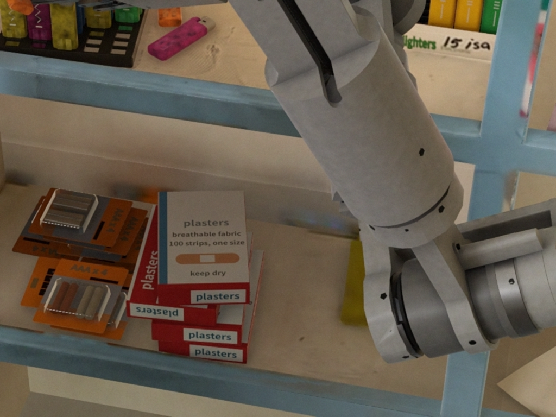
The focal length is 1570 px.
measured distance the yellow lighter at pixel [60, 20] to the plaster box at pixel [226, 327]: 0.41 m
the surface at [415, 277]–the battery pack at pixel [97, 215] distance: 0.86 m
distance between the surface at [77, 20] and the surface at [92, 225]: 0.38 m
